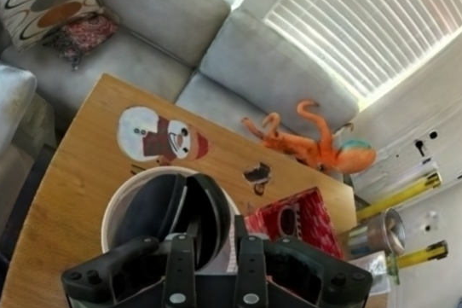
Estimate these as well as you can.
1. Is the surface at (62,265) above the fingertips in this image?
No.
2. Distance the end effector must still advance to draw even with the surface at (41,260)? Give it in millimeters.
25
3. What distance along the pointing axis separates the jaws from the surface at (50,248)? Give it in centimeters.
3.9
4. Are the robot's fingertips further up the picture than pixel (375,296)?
Yes.
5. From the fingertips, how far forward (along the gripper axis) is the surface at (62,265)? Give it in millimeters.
36
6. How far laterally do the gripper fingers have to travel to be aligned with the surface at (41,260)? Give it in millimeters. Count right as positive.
-198
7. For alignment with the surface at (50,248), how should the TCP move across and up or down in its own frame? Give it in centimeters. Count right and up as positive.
[-19.0, -6.4]
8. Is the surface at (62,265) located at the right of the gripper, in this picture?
No.
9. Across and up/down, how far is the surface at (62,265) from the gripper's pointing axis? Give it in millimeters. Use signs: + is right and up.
[-175, -82]
